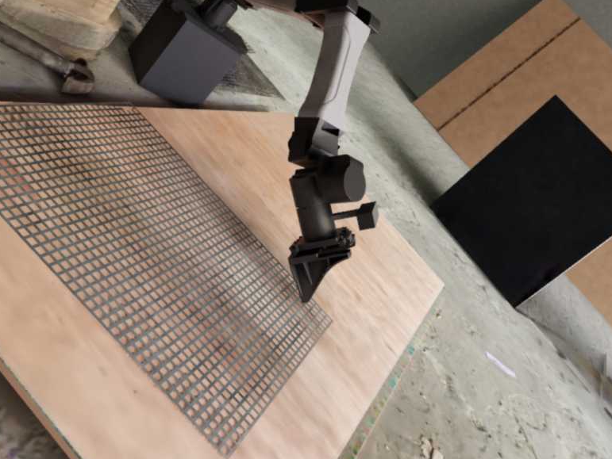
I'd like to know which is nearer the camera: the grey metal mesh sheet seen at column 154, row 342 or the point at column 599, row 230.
The grey metal mesh sheet seen at column 154, row 342, by the look of it.
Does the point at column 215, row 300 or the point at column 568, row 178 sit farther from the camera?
That's the point at column 568, row 178.
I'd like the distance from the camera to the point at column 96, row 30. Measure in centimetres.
Close to 118.8cm.
